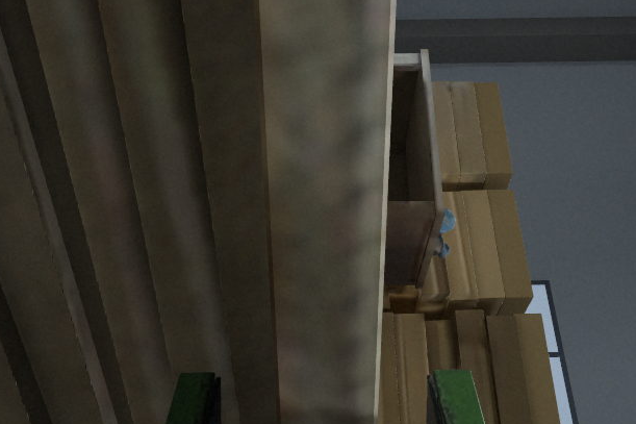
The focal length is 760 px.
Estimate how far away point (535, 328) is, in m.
1.815
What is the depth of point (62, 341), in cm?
23.0
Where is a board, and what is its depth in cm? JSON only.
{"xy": [344, 14], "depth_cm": 9.3}
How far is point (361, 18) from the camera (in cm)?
9.4
